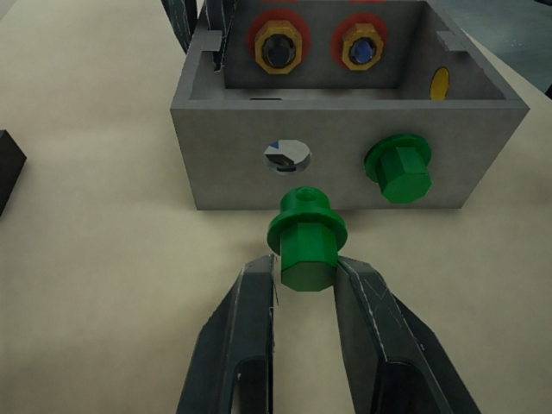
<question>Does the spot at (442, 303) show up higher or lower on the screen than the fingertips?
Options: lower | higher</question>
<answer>lower</answer>
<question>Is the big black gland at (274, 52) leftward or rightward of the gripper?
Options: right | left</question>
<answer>left</answer>
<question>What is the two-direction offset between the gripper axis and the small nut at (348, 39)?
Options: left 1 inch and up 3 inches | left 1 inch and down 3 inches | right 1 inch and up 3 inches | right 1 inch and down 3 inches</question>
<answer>right 1 inch and up 3 inches</answer>
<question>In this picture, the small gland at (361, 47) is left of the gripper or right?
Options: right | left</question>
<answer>right</answer>
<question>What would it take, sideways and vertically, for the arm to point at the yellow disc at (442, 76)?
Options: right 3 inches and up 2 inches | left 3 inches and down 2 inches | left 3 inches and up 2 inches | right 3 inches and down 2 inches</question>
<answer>right 3 inches and up 2 inches</answer>
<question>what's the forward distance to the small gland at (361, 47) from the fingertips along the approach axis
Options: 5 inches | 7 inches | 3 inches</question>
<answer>5 inches</answer>
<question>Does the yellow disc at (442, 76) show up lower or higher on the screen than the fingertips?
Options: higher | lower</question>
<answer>higher</answer>
